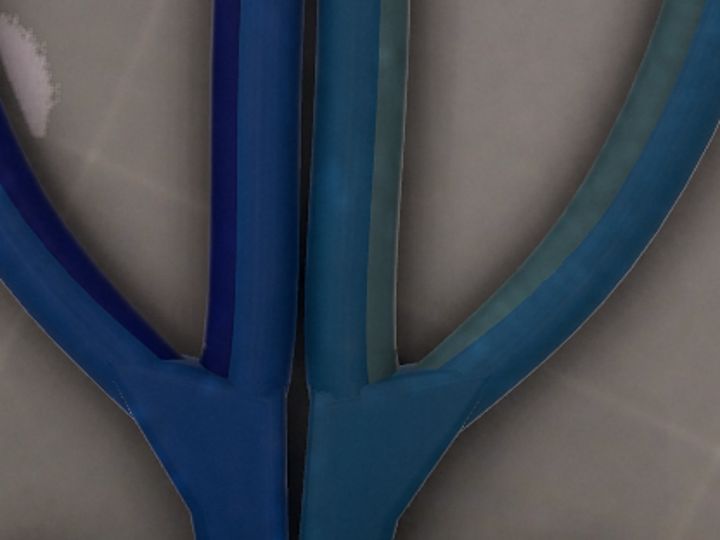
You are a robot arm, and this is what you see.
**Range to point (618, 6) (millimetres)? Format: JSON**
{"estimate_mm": 117}

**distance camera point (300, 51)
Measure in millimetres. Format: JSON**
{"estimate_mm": 114}

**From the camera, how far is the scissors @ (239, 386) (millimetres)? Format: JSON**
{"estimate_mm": 115}

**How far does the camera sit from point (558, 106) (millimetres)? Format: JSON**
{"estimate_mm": 118}

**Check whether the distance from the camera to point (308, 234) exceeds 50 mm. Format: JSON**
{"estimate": true}

